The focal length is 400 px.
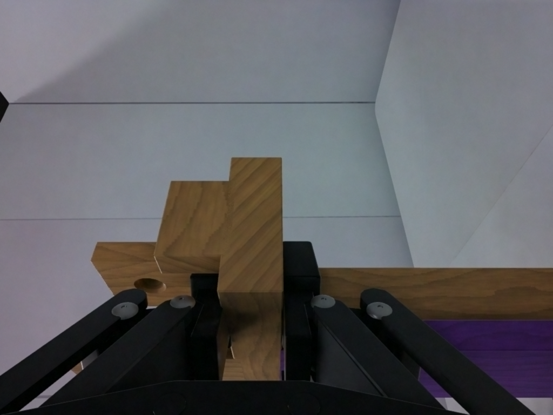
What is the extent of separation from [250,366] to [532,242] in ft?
1.538

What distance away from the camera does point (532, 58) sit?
459mm

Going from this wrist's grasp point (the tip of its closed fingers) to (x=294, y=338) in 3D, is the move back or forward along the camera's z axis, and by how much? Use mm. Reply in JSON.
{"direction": "back", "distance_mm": 33}

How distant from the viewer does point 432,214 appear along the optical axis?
74.9 centimetres

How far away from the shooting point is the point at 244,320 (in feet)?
0.265

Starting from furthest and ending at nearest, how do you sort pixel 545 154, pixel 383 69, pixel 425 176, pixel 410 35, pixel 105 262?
pixel 383 69 → pixel 410 35 → pixel 425 176 → pixel 545 154 → pixel 105 262

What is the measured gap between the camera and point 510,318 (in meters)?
0.109

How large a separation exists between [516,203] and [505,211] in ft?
0.082

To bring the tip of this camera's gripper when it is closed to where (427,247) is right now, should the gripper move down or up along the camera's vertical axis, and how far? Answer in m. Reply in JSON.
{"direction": "down", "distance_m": 0.060}

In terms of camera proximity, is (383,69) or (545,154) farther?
(383,69)

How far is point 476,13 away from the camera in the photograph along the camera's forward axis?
0.582 meters

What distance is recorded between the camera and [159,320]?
0.223 ft

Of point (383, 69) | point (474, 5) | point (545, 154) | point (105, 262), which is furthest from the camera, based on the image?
point (383, 69)

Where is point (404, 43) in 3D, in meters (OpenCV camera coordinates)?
(0.287, -0.367, 0.888)

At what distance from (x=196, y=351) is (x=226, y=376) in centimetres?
4.5

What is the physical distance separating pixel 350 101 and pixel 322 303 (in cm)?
119.3

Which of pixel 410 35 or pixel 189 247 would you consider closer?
pixel 189 247

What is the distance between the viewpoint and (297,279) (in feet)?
0.268

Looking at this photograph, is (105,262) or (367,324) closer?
(367,324)

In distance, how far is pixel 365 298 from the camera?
7.5 centimetres

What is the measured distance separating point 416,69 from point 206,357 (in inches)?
34.07

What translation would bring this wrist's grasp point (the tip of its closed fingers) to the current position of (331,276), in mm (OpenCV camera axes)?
(21, 4, 16)

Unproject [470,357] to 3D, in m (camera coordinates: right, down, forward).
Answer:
(0.048, 0.037, 0.097)

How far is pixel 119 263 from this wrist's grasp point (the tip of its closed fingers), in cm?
4.5

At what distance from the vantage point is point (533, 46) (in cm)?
45.6

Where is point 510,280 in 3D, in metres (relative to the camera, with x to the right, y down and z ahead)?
(0.069, 0.022, 0.116)
